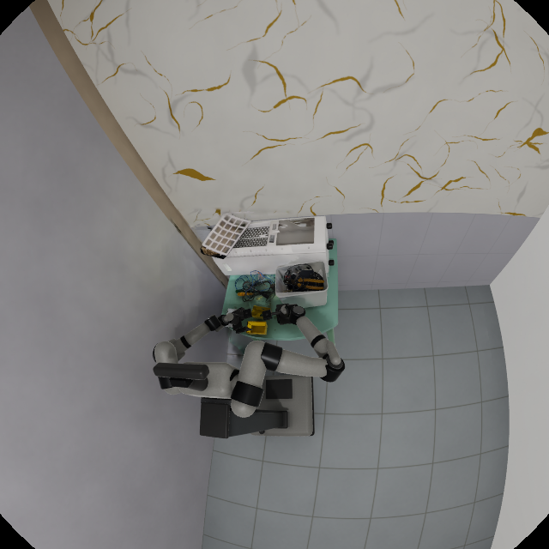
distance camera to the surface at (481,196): 1.1 metres
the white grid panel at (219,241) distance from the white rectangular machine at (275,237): 0.3 metres
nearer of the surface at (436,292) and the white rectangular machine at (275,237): the white rectangular machine at (275,237)
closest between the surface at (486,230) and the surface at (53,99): the surface at (53,99)
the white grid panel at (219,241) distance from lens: 1.4 metres
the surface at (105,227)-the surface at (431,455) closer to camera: the surface at (105,227)
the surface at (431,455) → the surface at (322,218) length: 1.9 metres
